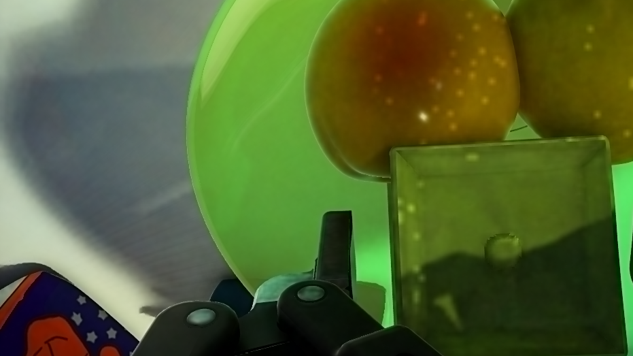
In this image, the peach @ (416, 26) sits on the gripper's left.
In this image, the spot at pixel (73, 283) sits on the gripper's left.
In this image, the spot at pixel (26, 220) sits on the gripper's left.
The Euclidean distance from the gripper fingertips to the spot at pixel (488, 135) is 25 mm.
